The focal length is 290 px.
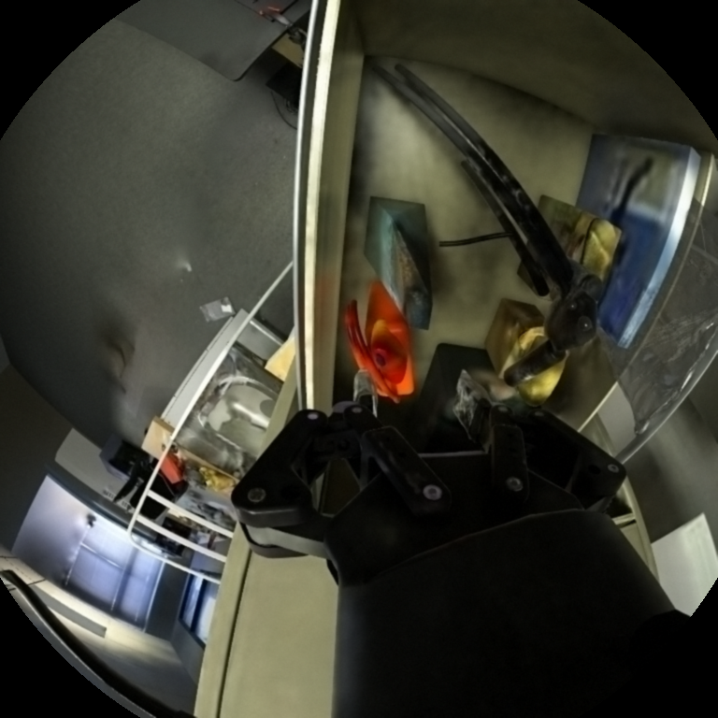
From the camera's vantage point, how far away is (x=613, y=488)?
0.069 m

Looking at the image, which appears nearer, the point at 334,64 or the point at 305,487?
the point at 305,487

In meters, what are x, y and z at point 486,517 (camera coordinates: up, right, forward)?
(-0.044, 0.036, 0.067)

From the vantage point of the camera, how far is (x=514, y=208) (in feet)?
0.495

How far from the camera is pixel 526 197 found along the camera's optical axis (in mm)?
150

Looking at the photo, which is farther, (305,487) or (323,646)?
(323,646)

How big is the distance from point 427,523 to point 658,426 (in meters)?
0.269

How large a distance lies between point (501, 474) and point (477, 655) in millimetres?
62

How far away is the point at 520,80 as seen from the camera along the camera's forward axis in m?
0.165

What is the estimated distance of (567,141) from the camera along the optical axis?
0.214 m

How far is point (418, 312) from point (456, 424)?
0.634 ft

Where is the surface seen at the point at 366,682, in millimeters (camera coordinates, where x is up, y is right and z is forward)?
(-49, 1, 24)

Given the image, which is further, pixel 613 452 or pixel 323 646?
pixel 613 452

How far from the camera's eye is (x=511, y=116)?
213mm

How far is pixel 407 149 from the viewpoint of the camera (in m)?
0.259

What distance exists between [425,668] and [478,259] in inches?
15.10

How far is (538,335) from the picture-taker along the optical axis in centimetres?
29.3
